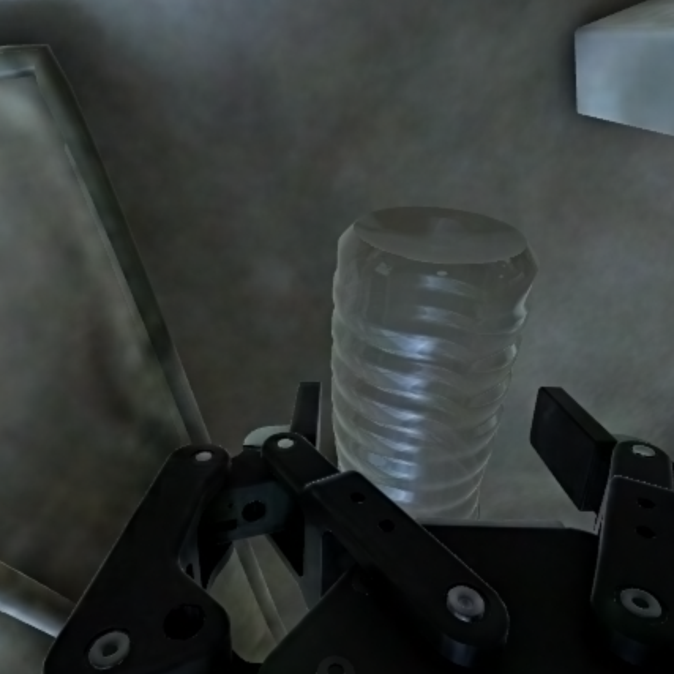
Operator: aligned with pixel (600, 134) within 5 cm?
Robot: No.
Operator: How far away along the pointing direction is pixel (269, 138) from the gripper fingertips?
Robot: 0.2 in.
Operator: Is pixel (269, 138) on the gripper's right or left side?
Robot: Left.
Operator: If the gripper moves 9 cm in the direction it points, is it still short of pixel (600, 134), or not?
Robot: No.
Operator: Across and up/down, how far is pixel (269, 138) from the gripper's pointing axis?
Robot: 2.0 in left; 3.3 in up.
